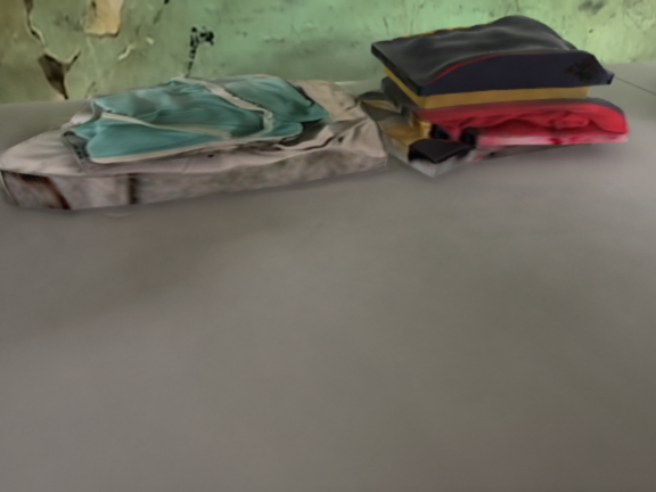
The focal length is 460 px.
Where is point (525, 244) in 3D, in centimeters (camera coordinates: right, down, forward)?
(10.5, -0.1, 24.6)

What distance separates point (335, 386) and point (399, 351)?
0.031 metres

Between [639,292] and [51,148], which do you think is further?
[51,148]

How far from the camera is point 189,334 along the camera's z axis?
19.5 cm

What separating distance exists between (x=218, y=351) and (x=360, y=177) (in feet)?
0.547

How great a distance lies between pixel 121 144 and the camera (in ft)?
0.921

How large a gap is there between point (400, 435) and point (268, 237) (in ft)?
0.435

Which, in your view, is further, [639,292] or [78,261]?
[78,261]

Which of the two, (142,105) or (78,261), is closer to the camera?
(78,261)

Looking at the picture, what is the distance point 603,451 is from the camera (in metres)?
0.151

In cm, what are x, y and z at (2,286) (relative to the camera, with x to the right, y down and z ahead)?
(-15.8, 2.0, 22.2)

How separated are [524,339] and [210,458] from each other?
13.0cm

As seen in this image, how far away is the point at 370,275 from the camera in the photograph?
0.742 feet

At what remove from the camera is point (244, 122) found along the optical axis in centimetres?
30.7

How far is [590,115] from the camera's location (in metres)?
0.325

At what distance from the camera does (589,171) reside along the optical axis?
12.37 inches

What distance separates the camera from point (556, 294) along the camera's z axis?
0.213 metres
